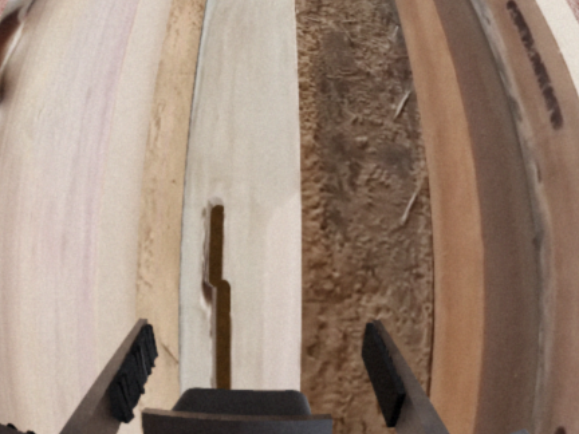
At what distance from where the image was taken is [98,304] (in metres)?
0.19

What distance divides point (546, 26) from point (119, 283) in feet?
1.25

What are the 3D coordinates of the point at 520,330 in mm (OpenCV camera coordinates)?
(174, 83, 206)

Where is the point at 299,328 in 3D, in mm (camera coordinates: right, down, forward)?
(7, 68, 199)

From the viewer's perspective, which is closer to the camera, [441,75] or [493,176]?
[493,176]

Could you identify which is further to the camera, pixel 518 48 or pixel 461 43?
pixel 461 43

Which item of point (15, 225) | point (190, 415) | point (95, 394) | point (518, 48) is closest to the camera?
point (190, 415)

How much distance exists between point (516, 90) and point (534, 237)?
122mm

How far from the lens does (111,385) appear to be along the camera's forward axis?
9.7cm

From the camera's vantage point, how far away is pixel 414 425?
0.298 ft

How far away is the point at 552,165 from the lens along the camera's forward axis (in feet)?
0.66

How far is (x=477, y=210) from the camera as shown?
0.727ft

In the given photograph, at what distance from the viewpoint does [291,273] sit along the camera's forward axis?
205 mm

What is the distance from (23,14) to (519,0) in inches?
18.00

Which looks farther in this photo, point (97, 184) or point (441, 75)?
point (441, 75)

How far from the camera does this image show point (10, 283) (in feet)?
0.59

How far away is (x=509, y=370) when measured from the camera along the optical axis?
0.654 ft

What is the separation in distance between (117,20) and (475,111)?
301 mm

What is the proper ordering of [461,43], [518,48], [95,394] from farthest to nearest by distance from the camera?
[461,43]
[518,48]
[95,394]

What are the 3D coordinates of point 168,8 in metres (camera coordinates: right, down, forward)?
(-0.130, -0.229, 0.310)

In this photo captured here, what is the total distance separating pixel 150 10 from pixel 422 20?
0.858 ft

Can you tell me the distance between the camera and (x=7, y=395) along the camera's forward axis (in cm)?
16.4

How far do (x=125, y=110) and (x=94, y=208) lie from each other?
0.08m
